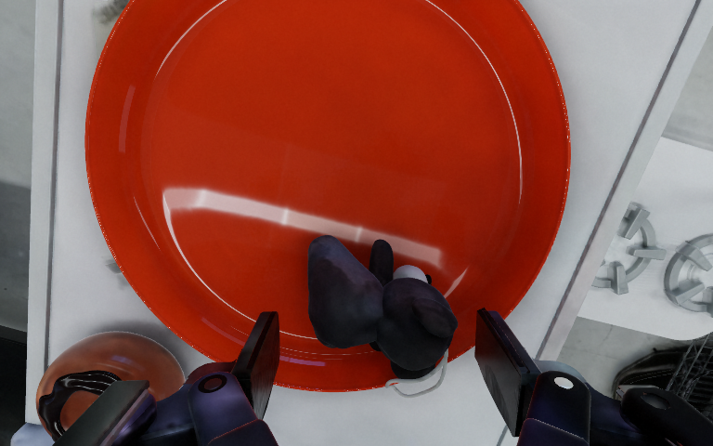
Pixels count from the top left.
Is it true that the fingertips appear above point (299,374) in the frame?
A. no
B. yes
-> B
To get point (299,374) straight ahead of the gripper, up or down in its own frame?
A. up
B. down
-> B
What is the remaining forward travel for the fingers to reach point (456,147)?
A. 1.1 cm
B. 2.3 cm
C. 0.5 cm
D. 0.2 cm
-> B
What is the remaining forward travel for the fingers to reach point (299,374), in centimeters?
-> 1.1 cm
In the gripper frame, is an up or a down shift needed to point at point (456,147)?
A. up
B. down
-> A
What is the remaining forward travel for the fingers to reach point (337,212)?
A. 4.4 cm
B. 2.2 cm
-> B
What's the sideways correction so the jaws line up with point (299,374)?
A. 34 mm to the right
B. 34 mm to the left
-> B
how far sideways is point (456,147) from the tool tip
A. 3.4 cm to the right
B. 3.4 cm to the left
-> A
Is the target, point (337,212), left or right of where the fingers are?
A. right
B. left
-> B
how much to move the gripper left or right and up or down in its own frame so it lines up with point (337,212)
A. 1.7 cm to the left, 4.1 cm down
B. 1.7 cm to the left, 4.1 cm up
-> B
